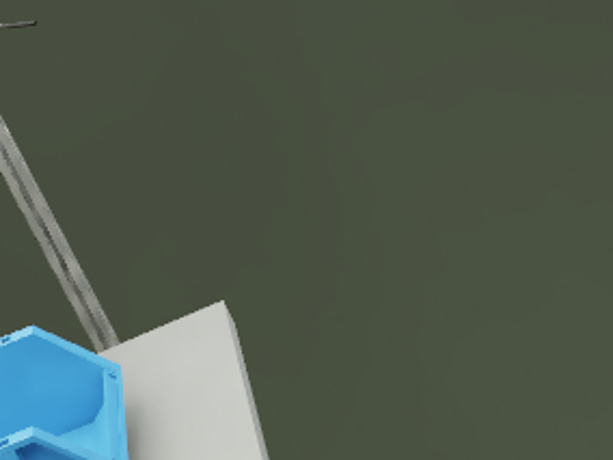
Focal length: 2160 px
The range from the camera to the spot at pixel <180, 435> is 159 cm.
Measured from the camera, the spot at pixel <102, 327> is 294 cm away.
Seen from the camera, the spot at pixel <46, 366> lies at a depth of 163 cm.
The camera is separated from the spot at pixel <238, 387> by 162 cm.
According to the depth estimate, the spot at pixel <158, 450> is 159 cm from the camera.
